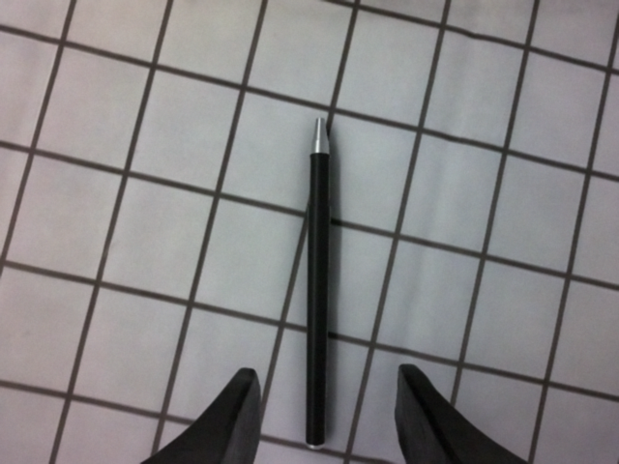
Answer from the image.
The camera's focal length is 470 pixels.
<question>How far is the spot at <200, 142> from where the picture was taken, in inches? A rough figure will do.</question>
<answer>8</answer>
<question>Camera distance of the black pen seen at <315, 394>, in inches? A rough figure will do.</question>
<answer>7</answer>
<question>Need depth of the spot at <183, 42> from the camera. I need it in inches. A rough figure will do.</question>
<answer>8</answer>
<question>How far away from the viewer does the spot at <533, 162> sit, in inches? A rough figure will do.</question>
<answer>8</answer>
